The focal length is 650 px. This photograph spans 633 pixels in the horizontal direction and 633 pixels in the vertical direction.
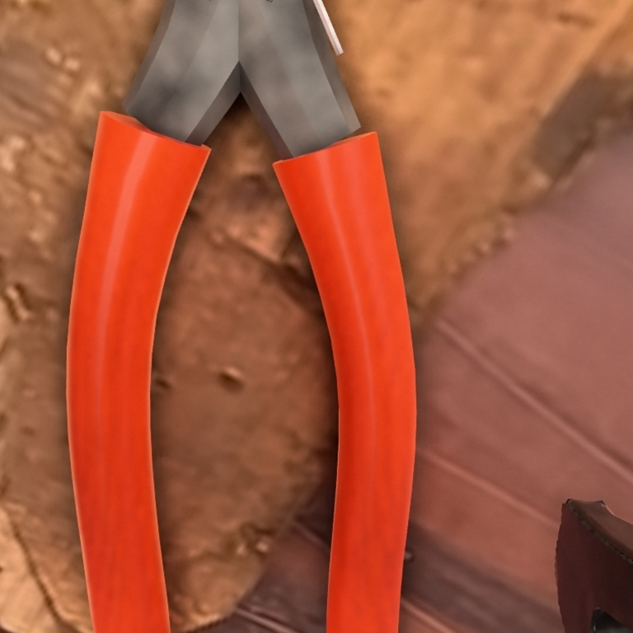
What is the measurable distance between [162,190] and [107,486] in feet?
0.156

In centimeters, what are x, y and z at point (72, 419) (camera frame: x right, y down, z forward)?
(-3.8, 1.6, 10.1)

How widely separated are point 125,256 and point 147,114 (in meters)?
0.020

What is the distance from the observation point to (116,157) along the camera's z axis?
0.087 m

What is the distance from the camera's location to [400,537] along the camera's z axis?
107 millimetres

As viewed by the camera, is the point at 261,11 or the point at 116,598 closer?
the point at 261,11

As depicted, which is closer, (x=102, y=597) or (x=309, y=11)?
(x=309, y=11)

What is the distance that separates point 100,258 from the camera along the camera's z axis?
9.2cm

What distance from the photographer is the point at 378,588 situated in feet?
0.354

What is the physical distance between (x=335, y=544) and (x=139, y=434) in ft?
0.123

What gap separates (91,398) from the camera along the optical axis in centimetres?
9.8

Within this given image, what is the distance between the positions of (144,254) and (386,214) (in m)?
0.035

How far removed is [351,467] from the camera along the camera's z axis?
10.3 centimetres

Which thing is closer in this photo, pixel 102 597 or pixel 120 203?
pixel 120 203

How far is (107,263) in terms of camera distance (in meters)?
0.092

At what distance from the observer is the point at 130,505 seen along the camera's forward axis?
0.105 meters

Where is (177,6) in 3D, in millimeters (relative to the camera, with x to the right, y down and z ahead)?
(-18, -41, 85)

